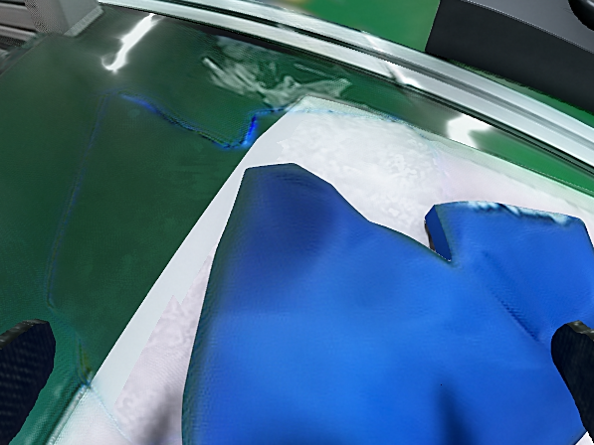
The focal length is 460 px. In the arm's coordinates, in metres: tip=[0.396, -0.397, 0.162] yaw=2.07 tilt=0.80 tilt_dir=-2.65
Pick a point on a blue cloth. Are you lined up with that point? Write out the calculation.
Blue cloth: at (292, 395)
Spot straight below the gripper: (303, 386)
Error right in the picture ≈ -0.004 m
Error up in the picture ≈ -0.003 m
Picture right, in the arm's axes = (cos(yaw), sin(yaw)) = (cos(2.07), sin(2.07)) = (-0.479, 0.878)
Picture up, in the arm's axes = (-sin(yaw), cos(yaw)) = (-0.878, -0.479)
Move = error right × picture right + error up × picture up = -0.004 × (-0.479, 0.878) + (-0.003) × (-0.878, -0.479) = (0.005, -0.002) m
New position = tip + move = (0.396, -0.397) + (0.005, -0.002) = (0.401, -0.399) m
Distance to move = √(0.005² + (-0.002)²) = 0.005 m
Lined up (within 0.02 m)? 0.005 < 0.02, so yes
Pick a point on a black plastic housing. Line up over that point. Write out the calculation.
Black plastic housing: at (586, 51)
Spot straight below the gripper: (303, 386)
Error right in the picture ≈ 0.196 m
Error up in the picture ≈ 0.210 m
Picture right, in the arm's axes = (cos(yaw), sin(yaw)) = (cos(2.07), sin(2.07)) = (-0.479, 0.878)
Picture up, in the arm's axes = (-sin(yaw), cos(yaw)) = (-0.878, -0.479)
Move = error right × picture right + error up × picture up = 0.196 × (-0.479, 0.878) + 0.210 × (-0.878, -0.479) = (-0.278, 0.071) m
New position = tip + move = (0.396, -0.397) + (-0.278, 0.071) = (0.118, -0.326) m
Distance to move = √((-0.278)² + 0.071²) = 0.287 m
Lined up already (within 0.02 m)? 0.287 ≥ 0.02, so no
